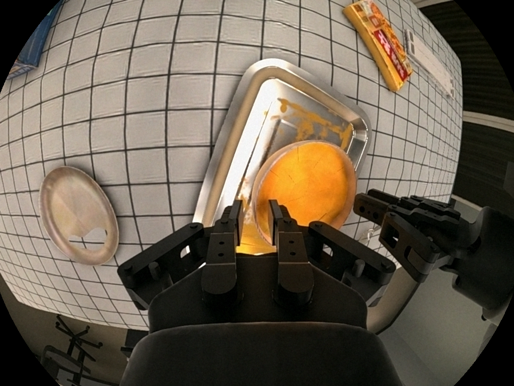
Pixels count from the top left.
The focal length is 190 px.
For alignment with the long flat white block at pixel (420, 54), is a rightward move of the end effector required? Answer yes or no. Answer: yes
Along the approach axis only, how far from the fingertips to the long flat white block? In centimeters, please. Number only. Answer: 13.6
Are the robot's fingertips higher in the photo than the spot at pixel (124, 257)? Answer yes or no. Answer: yes
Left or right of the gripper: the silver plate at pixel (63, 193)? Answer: left
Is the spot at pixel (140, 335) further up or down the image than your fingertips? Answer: down
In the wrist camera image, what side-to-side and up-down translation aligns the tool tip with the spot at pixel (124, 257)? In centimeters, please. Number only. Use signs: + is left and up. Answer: +17.5, -8.1
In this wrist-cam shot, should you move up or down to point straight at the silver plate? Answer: up
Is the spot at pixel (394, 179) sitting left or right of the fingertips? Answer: right
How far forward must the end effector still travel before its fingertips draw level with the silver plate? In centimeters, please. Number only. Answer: 0.6
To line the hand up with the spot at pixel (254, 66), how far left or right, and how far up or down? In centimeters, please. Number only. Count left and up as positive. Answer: +0.1, +13.1
